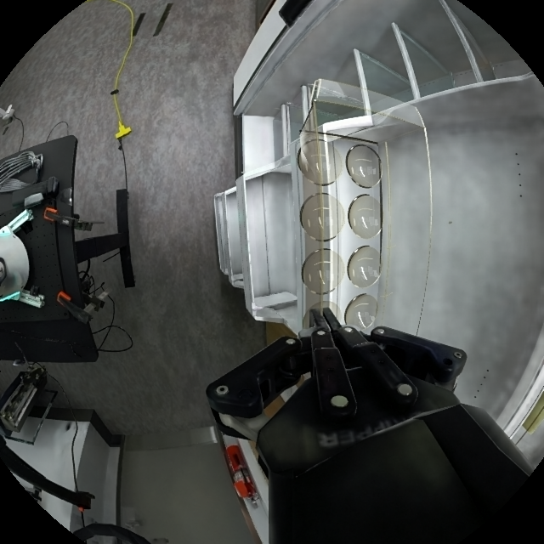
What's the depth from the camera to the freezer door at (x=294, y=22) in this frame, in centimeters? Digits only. 42.0
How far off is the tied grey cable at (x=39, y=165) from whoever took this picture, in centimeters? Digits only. 28.9
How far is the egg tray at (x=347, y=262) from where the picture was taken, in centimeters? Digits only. 21.1
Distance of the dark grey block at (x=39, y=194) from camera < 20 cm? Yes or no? no
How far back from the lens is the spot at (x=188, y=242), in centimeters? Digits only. 139.4
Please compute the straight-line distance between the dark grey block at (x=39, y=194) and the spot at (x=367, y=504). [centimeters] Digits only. 65.4
